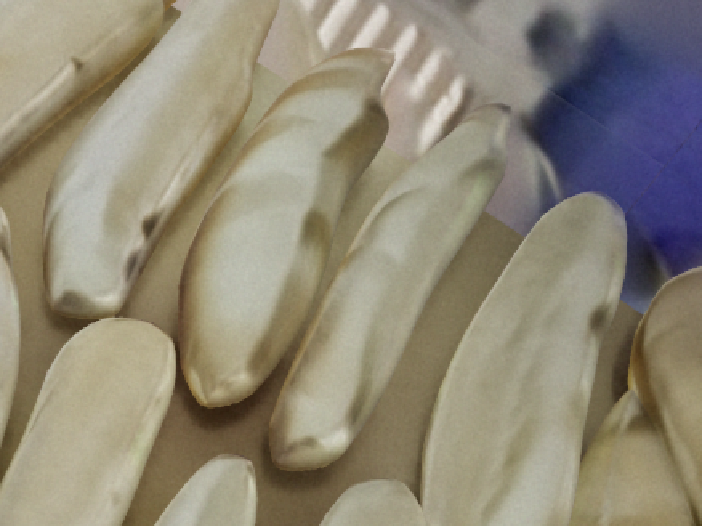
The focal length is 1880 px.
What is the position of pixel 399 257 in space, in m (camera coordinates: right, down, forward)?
(0.025, -0.003, 0.975)

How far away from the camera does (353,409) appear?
891mm

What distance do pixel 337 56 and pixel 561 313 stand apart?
205mm

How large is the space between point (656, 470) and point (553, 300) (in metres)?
0.106

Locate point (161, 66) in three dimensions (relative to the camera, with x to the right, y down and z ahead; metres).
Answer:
(-0.104, -0.108, 1.023)

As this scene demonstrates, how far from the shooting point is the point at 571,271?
105.9cm

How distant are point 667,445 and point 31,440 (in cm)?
38.4

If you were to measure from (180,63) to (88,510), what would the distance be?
34.1 centimetres

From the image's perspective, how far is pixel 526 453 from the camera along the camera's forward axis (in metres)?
0.925

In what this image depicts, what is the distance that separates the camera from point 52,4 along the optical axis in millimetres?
1013

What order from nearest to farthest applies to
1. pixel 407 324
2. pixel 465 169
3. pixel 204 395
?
1. pixel 204 395
2. pixel 407 324
3. pixel 465 169

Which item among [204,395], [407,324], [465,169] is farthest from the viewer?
[465,169]

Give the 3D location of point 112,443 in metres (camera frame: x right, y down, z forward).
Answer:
(-0.100, 0.076, 0.793)

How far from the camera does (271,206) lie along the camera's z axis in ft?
3.097

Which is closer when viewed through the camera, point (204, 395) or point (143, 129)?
point (204, 395)

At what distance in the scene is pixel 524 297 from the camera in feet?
3.378

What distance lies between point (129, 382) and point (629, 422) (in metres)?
0.331

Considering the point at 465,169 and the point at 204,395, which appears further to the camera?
the point at 465,169

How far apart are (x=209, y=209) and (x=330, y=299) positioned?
0.078 meters

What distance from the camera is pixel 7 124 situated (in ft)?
3.084

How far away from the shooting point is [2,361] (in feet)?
2.595

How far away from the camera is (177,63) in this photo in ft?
3.377
